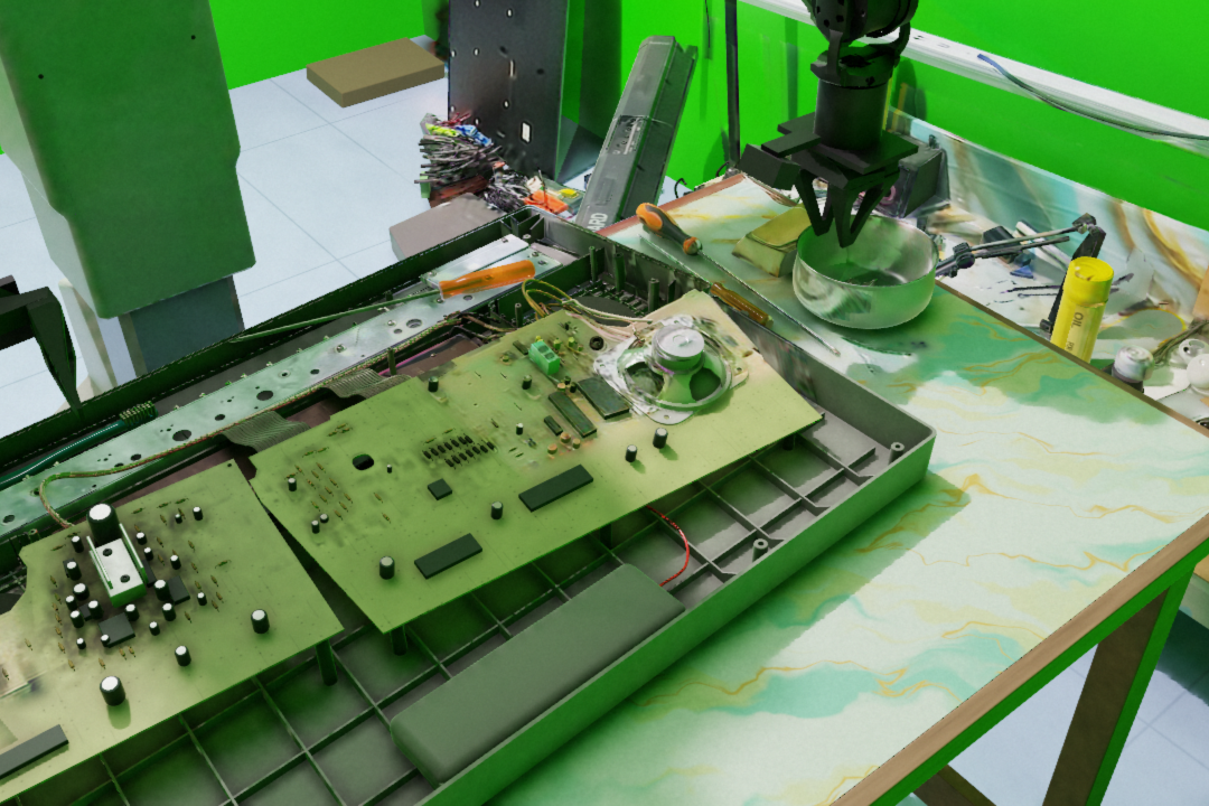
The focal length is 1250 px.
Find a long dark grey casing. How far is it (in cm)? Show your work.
Position in the image: (663, 99)
Edges: (611, 125), (672, 148)
Size in the image = √((672 - 611)² + (148 - 125)²) = 65 px
Real size ≈ 12.6 cm
Distance = focal length × real size / size in the image = 1250 × 12.6 / 65 = 242.3 cm
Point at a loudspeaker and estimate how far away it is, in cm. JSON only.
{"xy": [685, 358], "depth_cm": 94.3}
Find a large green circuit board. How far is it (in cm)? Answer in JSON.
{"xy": [483, 452], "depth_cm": 89.1}
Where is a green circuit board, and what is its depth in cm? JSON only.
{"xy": [97, 659], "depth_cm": 74.3}
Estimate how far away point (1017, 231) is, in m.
2.246
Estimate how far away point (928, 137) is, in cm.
233.9
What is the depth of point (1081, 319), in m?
1.841
